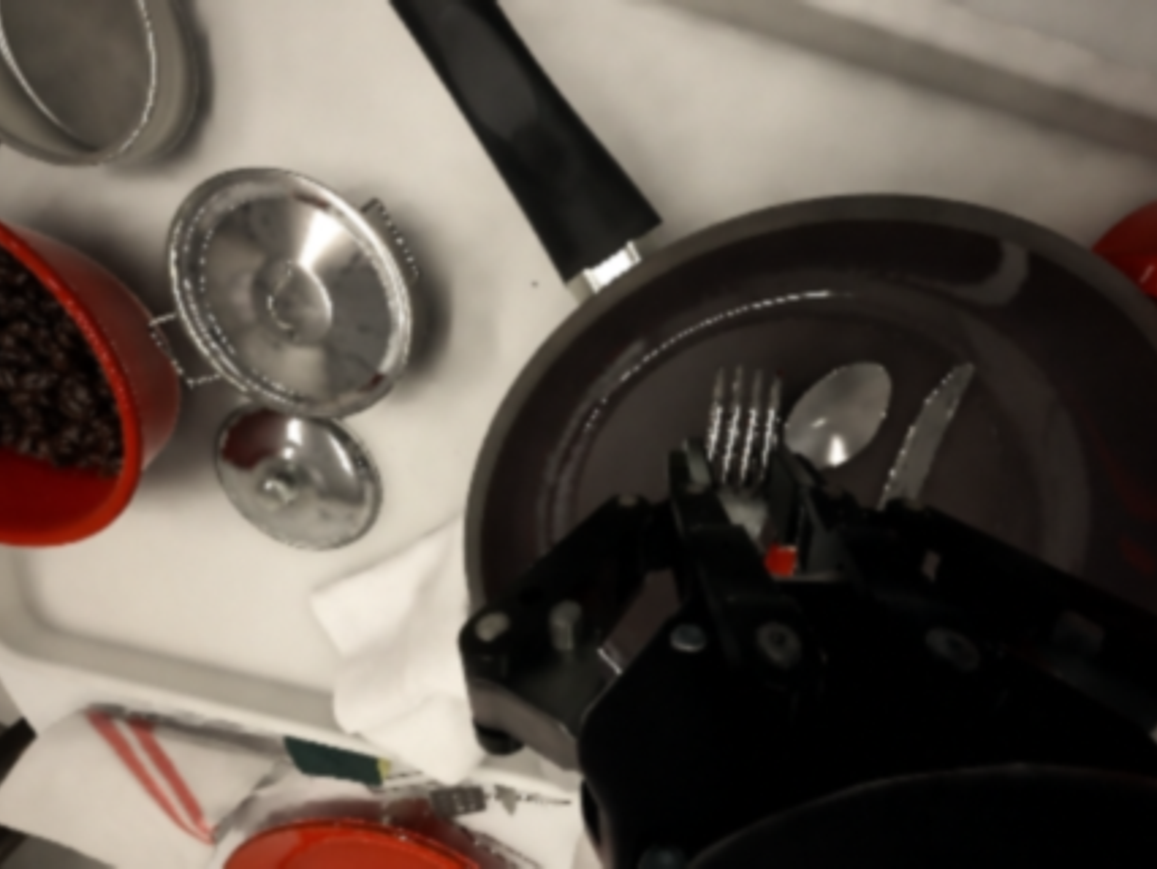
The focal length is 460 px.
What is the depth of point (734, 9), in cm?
17.0
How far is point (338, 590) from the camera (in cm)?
27.8
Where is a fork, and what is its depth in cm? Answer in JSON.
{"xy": [756, 511], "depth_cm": 15.9}
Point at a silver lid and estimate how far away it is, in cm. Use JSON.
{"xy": [275, 465], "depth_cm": 24.6}
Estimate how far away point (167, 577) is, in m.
0.293
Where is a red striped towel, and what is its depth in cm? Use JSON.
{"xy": [167, 799], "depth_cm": 31.5}
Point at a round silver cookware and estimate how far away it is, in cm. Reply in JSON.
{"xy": [332, 294], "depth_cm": 18.7}
